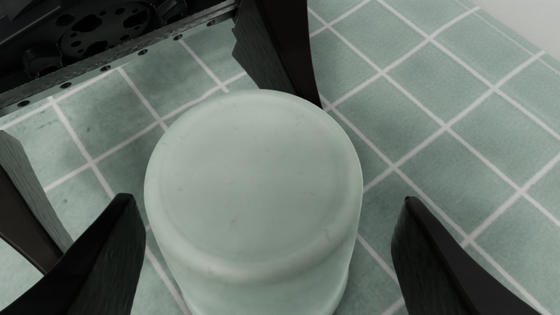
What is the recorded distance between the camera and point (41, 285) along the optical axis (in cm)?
10.1

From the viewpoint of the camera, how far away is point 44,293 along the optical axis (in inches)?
3.85

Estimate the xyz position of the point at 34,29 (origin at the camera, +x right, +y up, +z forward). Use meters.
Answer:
(-0.076, 0.040, 0.130)

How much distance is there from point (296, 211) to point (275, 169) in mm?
14

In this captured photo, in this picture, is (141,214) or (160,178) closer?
(160,178)

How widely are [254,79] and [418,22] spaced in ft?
0.41

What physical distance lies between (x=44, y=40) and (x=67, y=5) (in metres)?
0.02

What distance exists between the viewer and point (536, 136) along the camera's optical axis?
218mm

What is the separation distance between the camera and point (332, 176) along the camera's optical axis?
0.374ft

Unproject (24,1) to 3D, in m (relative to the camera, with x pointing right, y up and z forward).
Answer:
(-0.076, 0.047, 0.126)

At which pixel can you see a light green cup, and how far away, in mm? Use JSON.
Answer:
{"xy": [264, 175], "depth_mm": 114}

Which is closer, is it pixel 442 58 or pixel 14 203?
pixel 14 203

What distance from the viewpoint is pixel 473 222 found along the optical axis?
0.20 metres

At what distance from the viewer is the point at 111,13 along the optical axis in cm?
15.0

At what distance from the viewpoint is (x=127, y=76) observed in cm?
23.6

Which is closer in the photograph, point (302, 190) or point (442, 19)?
point (302, 190)

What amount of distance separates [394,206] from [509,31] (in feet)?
0.47

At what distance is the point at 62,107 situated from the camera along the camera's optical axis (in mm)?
228
